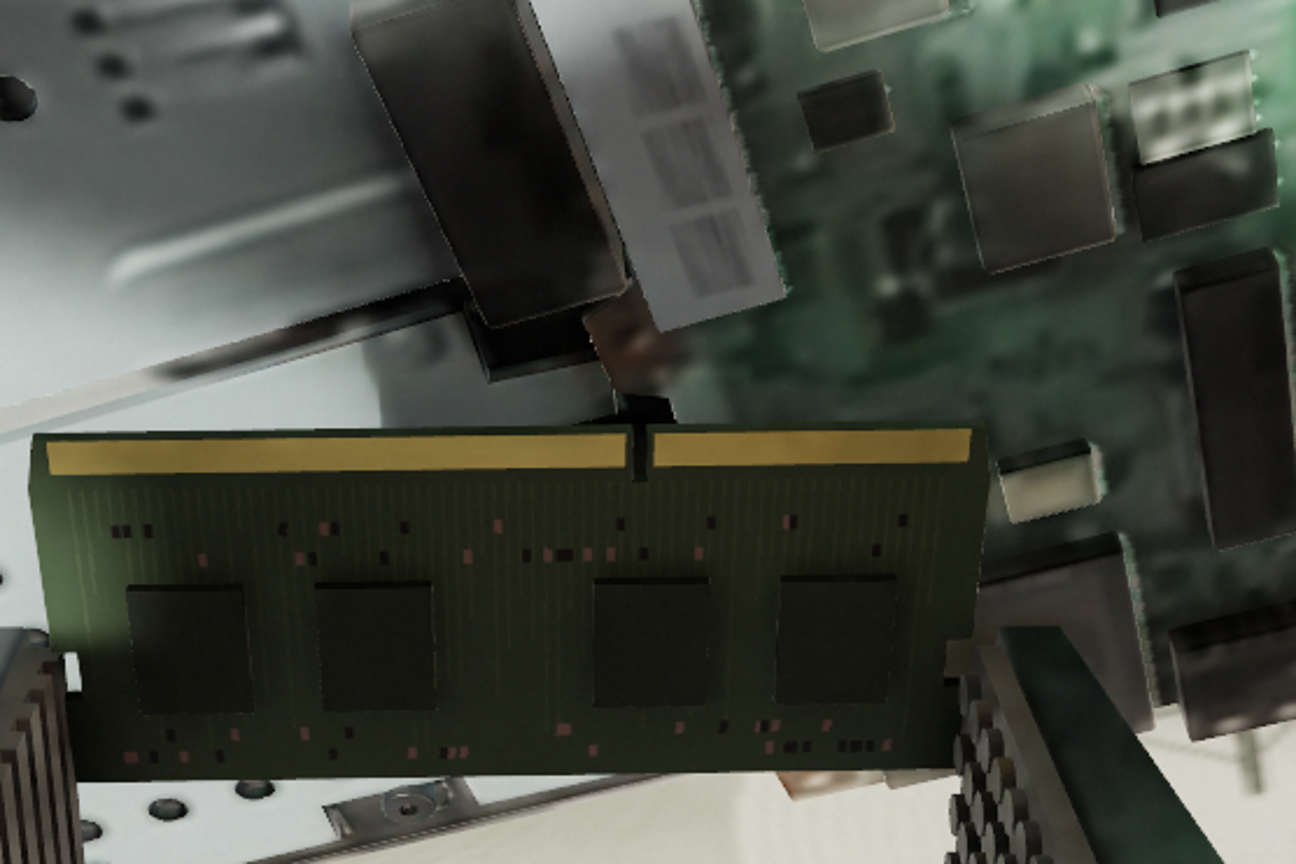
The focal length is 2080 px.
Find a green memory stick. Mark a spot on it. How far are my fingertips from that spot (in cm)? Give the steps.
Where the fingertips would meet: at (514, 729), depth ~ 16.4 cm
Green memory stick: at (516, 574), depth ~ 14.9 cm
Ahead = object depth - fingertip depth = 14.9 - 16.4 = -1.5 cm
Right of the fingertips ~ 0.0 cm
Down from the fingertips ~ -1.3 cm
Distance = sqrt(ahead**2 + right**2 + down**2) = sqrt((-1.5)**2 + 0.0**2 + (-1.3)**2) = 2.0 cm
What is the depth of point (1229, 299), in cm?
16.8
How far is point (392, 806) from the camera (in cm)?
22.6
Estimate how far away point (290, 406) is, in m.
0.184
